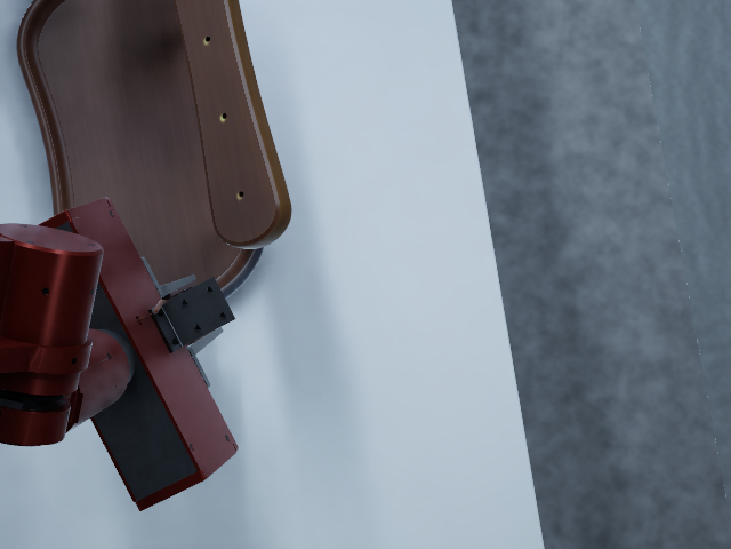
[request] So how far away from us is the brown wooden board located at (x=224, y=114) in this picture, in meters?
[reply] The distance between the lens and the brown wooden board located at (x=224, y=114) is 1.21 meters.
[request] How far back from the lens is the point at (x=375, y=164), in meters?
[reply] Measured from the camera, the point at (x=375, y=164) is 1.40 meters away.
[request] What's the spatial distance between the brown wooden board located at (x=224, y=114) and the point at (x=640, y=519), in meters?
[reply] The 3D distance between the brown wooden board located at (x=224, y=114) and the point at (x=640, y=519) comes to 1.05 meters.
[request] How far is it from the point at (x=267, y=0) over to the point at (x=711, y=383), in meters?
[reply] The real-world distance between the point at (x=267, y=0) and the point at (x=711, y=383) is approximately 0.92 meters.
[request] From this vantage point, how far off is the point at (x=79, y=110), in meters?
[reply] From where the picture was taken, the point at (x=79, y=110) is about 1.38 meters away.
